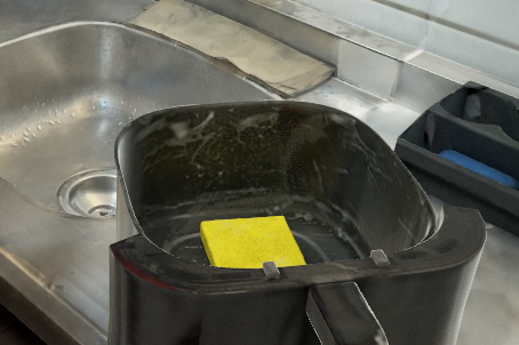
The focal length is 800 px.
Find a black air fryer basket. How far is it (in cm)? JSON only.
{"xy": [309, 155], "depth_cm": 75.9}
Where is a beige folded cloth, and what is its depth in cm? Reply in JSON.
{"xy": [216, 29], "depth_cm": 112.9}
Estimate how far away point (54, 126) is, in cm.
116.9
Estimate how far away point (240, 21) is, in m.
1.121
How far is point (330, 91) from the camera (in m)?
1.002
